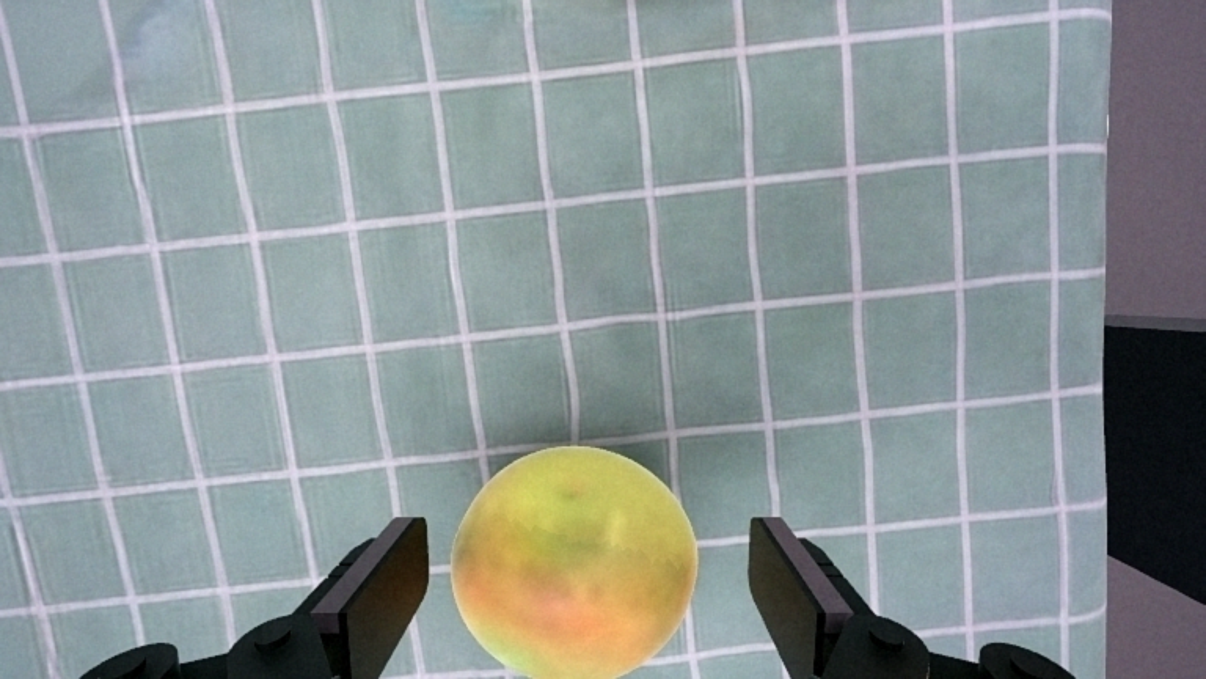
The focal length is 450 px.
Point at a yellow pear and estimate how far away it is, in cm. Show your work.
Location: (608, 536)
Edges: (451, 562), (696, 562)
Apparent size = 696 − 451 = 245 px
Actual size ≈ 7.0 cm
Depth = focal length × actual size ÷ apparent size = 450 × 7.0 ÷ 245 = 12.9 cm
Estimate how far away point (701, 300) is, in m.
0.175
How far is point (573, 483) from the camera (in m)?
0.136
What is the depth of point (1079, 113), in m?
0.171
